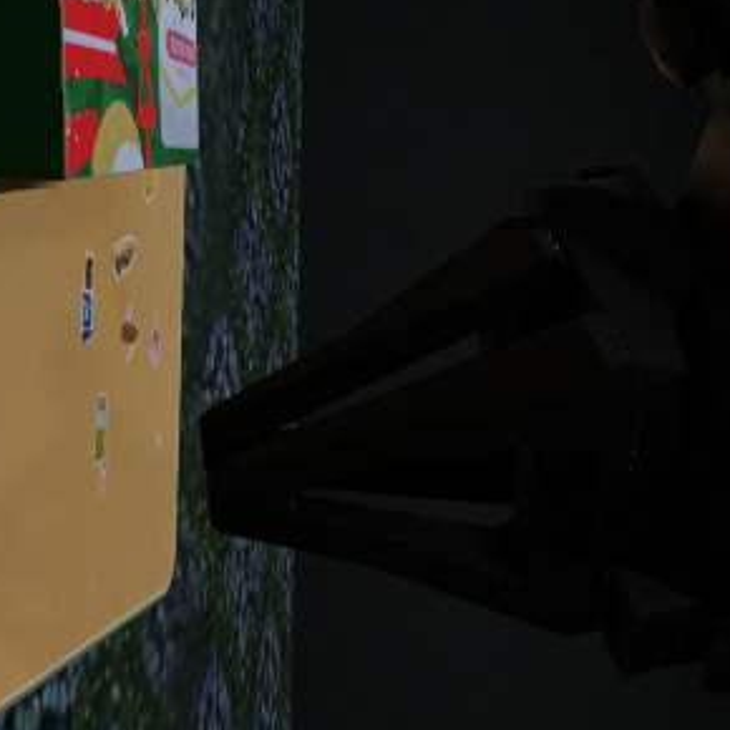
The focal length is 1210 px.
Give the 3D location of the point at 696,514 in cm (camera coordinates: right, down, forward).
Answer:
(6.8, 3.1, 24.5)

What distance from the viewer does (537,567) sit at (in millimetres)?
234

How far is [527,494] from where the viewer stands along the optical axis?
9.21 inches

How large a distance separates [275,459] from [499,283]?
5.5 centimetres

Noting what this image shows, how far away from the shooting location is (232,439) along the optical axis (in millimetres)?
244

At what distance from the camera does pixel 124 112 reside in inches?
12.91

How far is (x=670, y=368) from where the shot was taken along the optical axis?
0.682 ft

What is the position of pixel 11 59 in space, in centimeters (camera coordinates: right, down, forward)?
(-8.0, -7.0, 28.1)

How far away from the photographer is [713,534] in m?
0.24

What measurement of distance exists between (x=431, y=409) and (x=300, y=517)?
0.116 ft

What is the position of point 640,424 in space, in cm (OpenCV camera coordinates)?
(4.9, 1.1, 21.2)

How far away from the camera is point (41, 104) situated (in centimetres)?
28.2

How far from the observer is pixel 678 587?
231 millimetres

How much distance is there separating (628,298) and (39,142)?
142mm

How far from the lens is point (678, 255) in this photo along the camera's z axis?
0.23m

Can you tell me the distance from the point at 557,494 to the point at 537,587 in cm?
2.0
